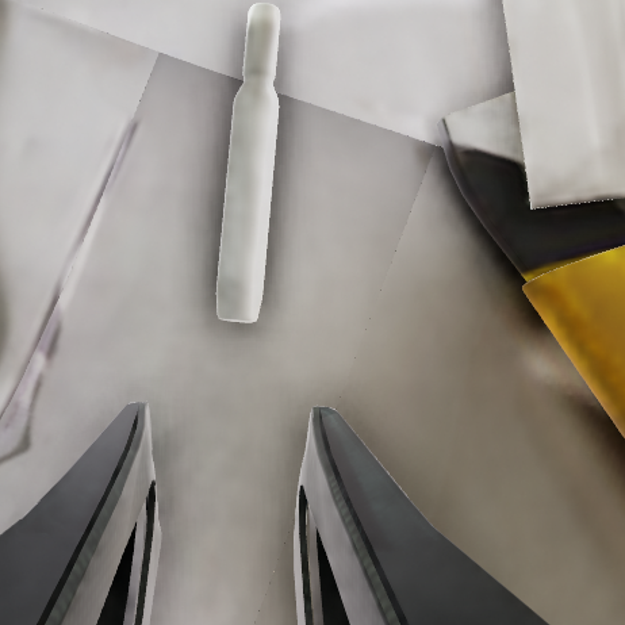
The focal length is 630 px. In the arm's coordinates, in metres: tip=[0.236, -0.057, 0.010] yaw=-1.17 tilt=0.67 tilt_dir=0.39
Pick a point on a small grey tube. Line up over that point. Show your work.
Small grey tube: pixel (260, 37)
Spot straight below the gripper: (224, 426)
Error right in the image ≈ 0.005 m
Error up in the image ≈ 0.073 m
Image right, in the arm's axes = (cos(yaw), sin(yaw)) = (cos(-1.17), sin(-1.17)) = (0.390, -0.921)
Image up, in the arm's axes = (-sin(yaw), cos(yaw)) = (0.921, 0.390)
Move = error right × image right + error up × image up = 0.005 × (0.390, -0.921) + 0.073 × (0.921, 0.390) = (0.069, 0.024) m
Goal = tip + move = (0.236, -0.057) + (0.069, 0.024) = (0.305, -0.033) m
Length of the move = √(0.069² + 0.024²) = 0.073 m
Lined up already (within 0.02 m)? 0.073 ≥ 0.02, so no
